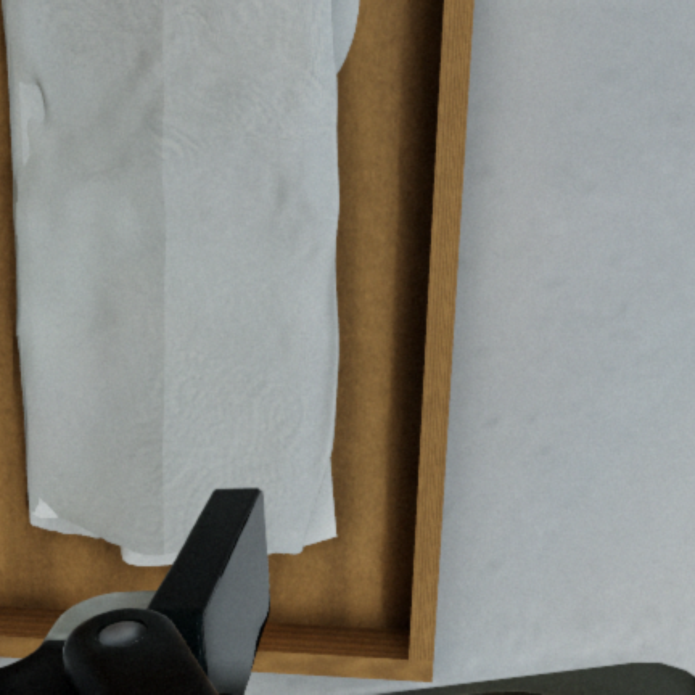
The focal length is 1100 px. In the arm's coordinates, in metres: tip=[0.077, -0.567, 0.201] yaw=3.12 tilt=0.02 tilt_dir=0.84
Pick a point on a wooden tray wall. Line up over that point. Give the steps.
Wooden tray wall: pixel (333, 647)
Going straight down, the gripper lands at: (485, 259)
Offset right in the image ≈ -0.048 m
Offset up in the image ≈ -0.125 m
Image right, in the arm's axes = (cos(yaw), sin(yaw)) = (cos(3.12), sin(3.12)) = (-1.000, 0.022)
Image up, in the arm's axes = (-sin(yaw), cos(yaw)) = (-0.022, -1.000)
Move = offset right × image right + offset up × image up = -0.048 × (-1.000, 0.022) + (-0.125) × (-0.022, -1.000) = (0.051, 0.124) m
New position = tip + move = (0.077, -0.567) + (0.051, 0.124) = (0.128, -0.443) m
Distance to move = √(0.051² + 0.124²) = 0.134 m
Lined up before the move (within 0.02 m)? 0.134 ≥ 0.02, so no
